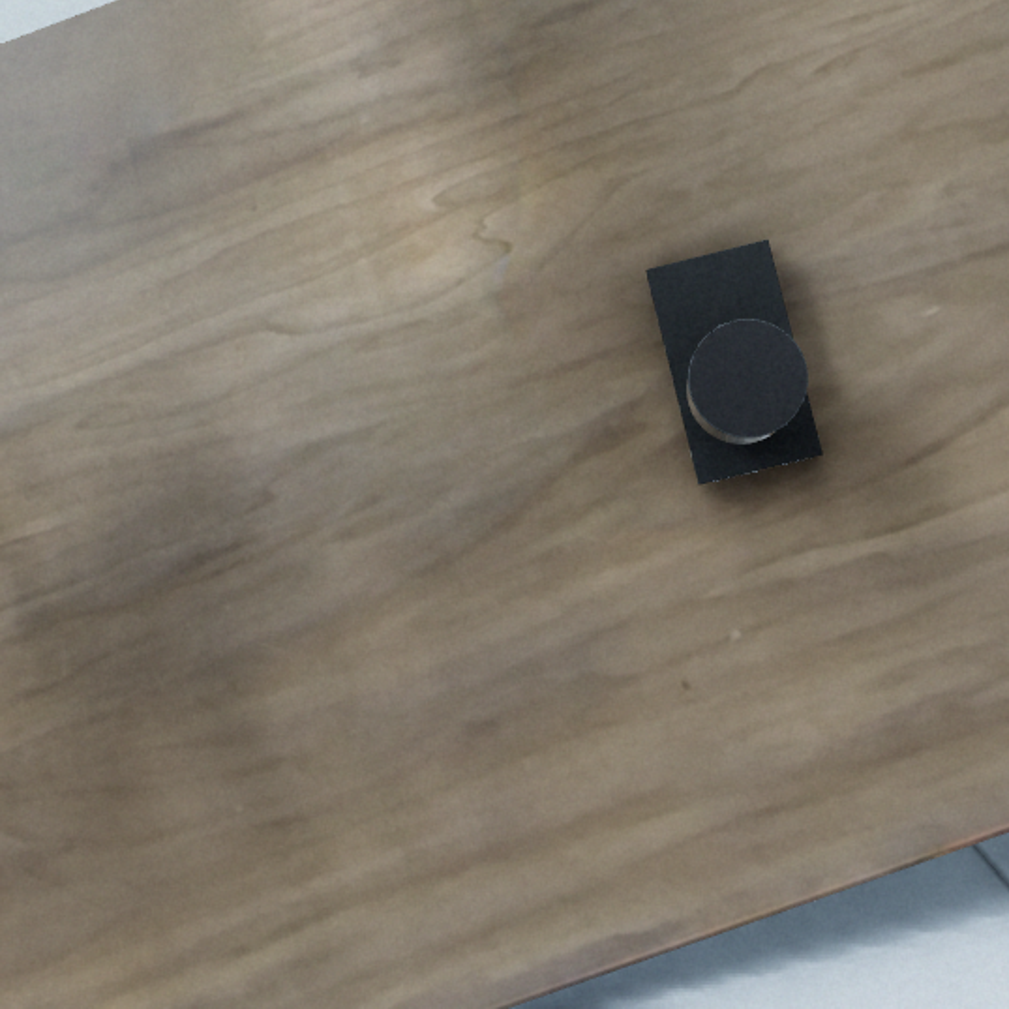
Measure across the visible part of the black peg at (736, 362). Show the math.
Physical size ≈ 11.6 cm
Opposite edges: (709, 253), (763, 470)
Size in the image = √((763 - 709)² + (470 - 253)²) = 224 px
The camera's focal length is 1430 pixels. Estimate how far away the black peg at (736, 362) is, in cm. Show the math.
Depth = focal length × physical size / size in the image = 1430 × 11.6 / 224 = 74.1 cm
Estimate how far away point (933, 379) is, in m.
0.764
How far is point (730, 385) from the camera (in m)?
0.667
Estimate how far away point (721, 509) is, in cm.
76.6
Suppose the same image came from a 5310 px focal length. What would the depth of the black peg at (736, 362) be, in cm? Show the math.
Depth = focal length × physical size / size in the image = 5310 × 11.6 / 224 = 275.0 cm
